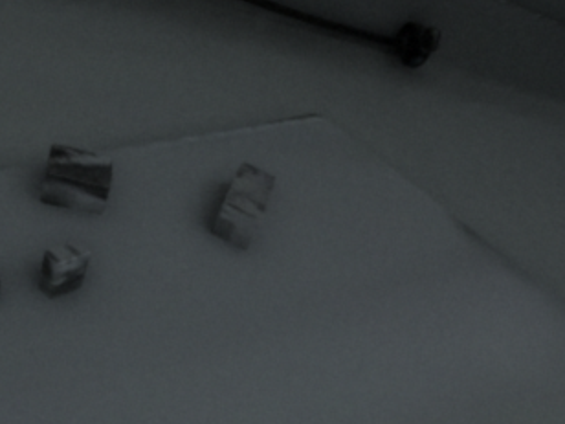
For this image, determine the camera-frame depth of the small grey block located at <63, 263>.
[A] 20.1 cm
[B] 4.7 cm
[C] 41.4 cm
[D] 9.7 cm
A
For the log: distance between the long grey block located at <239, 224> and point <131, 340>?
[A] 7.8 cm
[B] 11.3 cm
A
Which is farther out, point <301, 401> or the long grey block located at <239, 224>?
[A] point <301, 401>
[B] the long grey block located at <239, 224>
B
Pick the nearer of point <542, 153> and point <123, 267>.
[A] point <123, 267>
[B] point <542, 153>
A
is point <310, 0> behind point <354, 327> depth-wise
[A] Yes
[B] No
A
